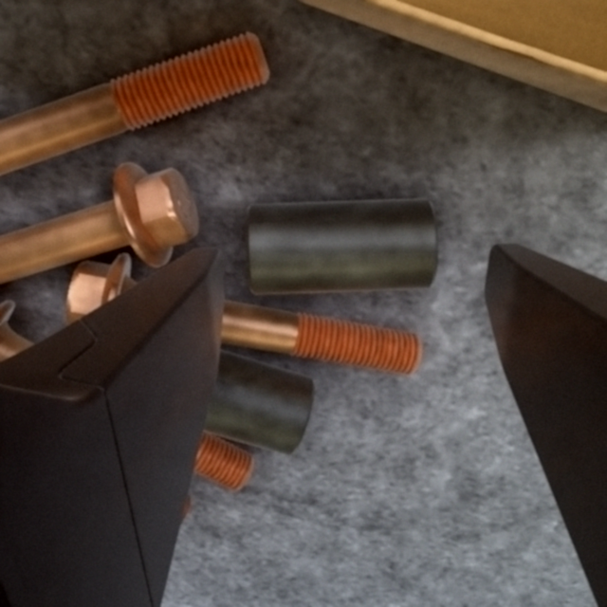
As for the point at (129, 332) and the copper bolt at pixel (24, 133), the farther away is the copper bolt at pixel (24, 133).
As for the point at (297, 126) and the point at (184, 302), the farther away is the point at (297, 126).
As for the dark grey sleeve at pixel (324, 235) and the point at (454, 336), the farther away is the point at (454, 336).
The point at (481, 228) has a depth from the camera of 13.6 cm.
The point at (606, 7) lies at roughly 11.7 cm from the camera.
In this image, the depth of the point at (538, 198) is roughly 13.4 cm.
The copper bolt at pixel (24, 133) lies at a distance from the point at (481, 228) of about 9.2 cm.
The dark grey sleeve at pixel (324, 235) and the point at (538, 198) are 4.9 cm apart.
